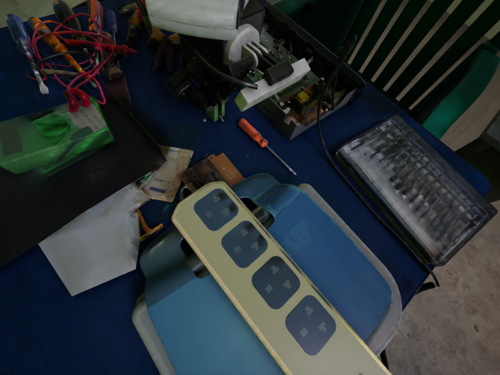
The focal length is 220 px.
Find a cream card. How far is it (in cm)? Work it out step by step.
Position in the image: (178, 161)
Endpoints: (154, 199), (176, 147)
Apparent span = √((176 - 154)² + (199 - 147)²) = 56 px
Real span ≈ 8.5 cm
Depth = focal length · real span / apparent span = 220 · 8.5 / 56 = 33.4 cm
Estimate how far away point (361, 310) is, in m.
0.231
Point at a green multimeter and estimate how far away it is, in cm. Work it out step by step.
Position in the image: (73, 133)
Endpoints: (42, 109), (60, 160)
Apparent span = √((60 - 42)² + (160 - 109)²) = 54 px
Real span ≈ 7.4 cm
Depth = focal length · real span / apparent span = 220 · 7.4 / 54 = 30.1 cm
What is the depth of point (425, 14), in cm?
63.6
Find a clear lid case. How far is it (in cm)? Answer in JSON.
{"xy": [419, 171], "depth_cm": 33.5}
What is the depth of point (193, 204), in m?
0.222
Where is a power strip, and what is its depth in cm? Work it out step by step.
Position in the image: (259, 271)
Endpoints: (246, 322), (303, 272)
Apparent span = √((303 - 246)² + (322 - 272)²) = 76 px
Real span ≈ 6.5 cm
Depth = focal length · real span / apparent span = 220 · 6.5 / 76 = 18.8 cm
